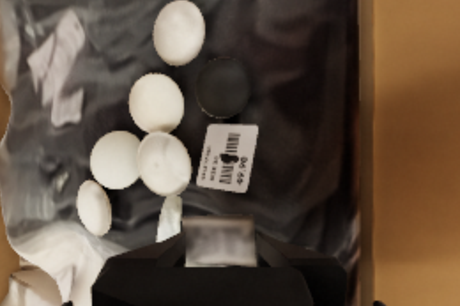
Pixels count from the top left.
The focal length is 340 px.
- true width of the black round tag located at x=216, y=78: 4 centimeters
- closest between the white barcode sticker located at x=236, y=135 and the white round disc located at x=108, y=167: The white barcode sticker
